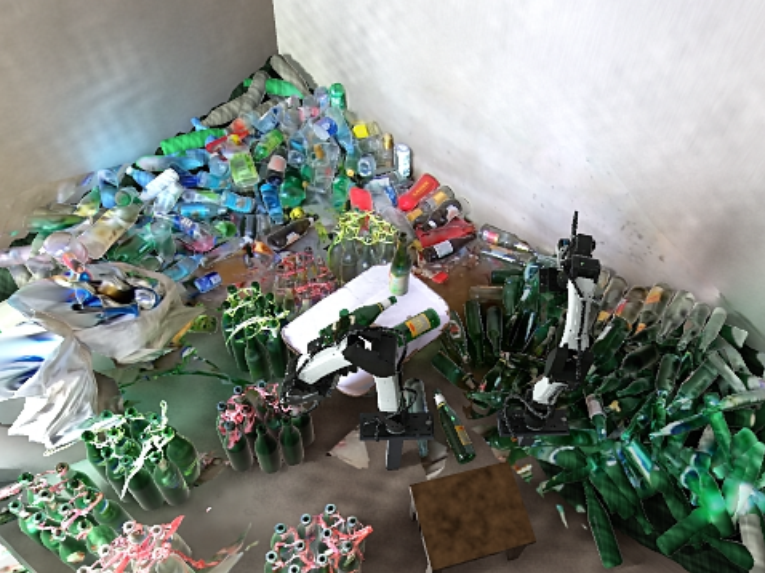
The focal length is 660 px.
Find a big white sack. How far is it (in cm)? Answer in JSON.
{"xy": [7, 426], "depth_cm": 171.0}
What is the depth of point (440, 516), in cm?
181.6
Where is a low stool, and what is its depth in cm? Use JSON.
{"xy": [480, 511], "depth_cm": 184.0}
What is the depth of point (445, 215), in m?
2.63
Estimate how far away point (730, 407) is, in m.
2.00
